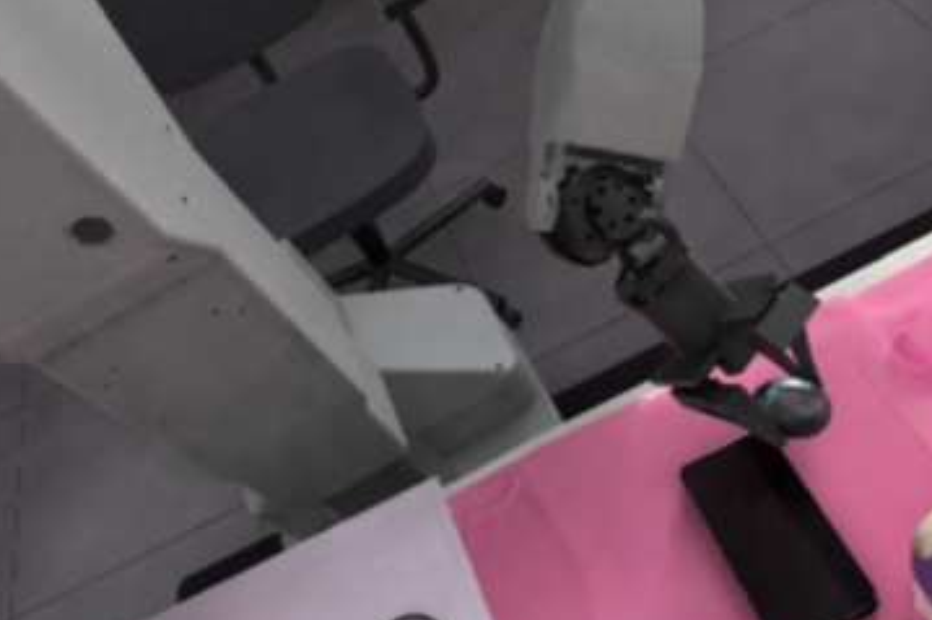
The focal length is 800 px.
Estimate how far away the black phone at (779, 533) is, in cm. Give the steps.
Actual span ≈ 8.1 cm
Edge pixels: (727, 563), (822, 510)
Span in the image = √((822 − 727)² + (563 − 510)²) = 109 px
Distance from the camera = focal length × actual span / span in the image = 800 × 8.1 / 109 = 59.4 cm
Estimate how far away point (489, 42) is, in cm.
230.0
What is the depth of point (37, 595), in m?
1.735
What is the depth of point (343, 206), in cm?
136.7
